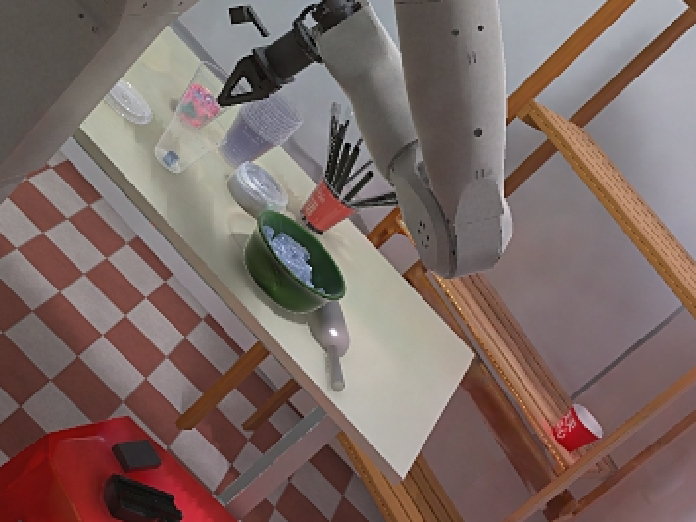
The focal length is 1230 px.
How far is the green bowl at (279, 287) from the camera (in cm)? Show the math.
True span ≈ 15.1 cm
Edges: (253, 229), (327, 302)
Span in pixels = √((327 − 253)² + (302 − 229)²) = 104 px
Depth = focal length × true span ÷ span in pixels = 1230 × 15.1 ÷ 104 = 178.6 cm
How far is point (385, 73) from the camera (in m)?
1.62
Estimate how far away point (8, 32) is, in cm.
144.8
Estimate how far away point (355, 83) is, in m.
1.64
